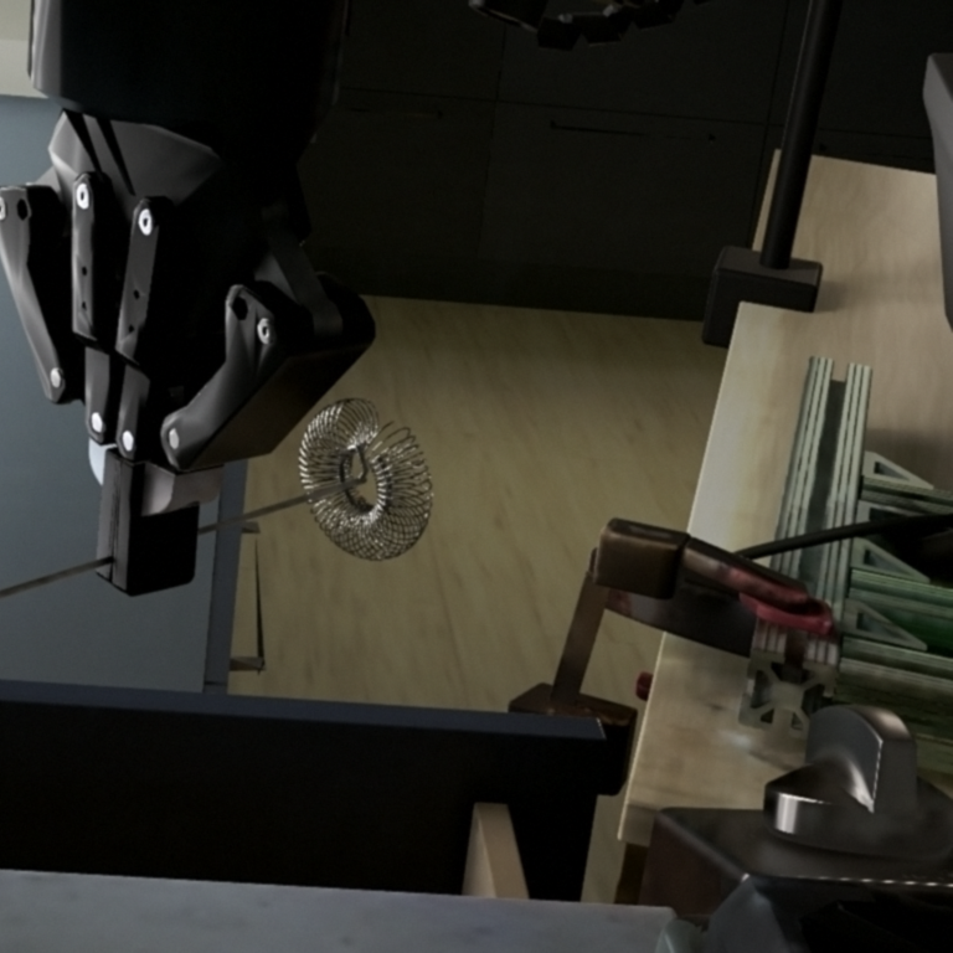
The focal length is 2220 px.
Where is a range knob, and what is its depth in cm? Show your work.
Pixel: (854, 788)
Edges: (855, 852), (867, 706)
Size in pixels = √((867 - 855)² + (852 - 706)²) = 146 px
Actual size ≈ 4.0 cm
Distance = focal length × actual size / size in pixels = 2220 × 4.0 / 146 = 60.8 cm
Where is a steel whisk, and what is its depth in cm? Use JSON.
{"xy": [349, 452], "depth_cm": 61.0}
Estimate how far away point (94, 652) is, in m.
1.742
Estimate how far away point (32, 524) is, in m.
1.701
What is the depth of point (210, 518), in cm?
170.5
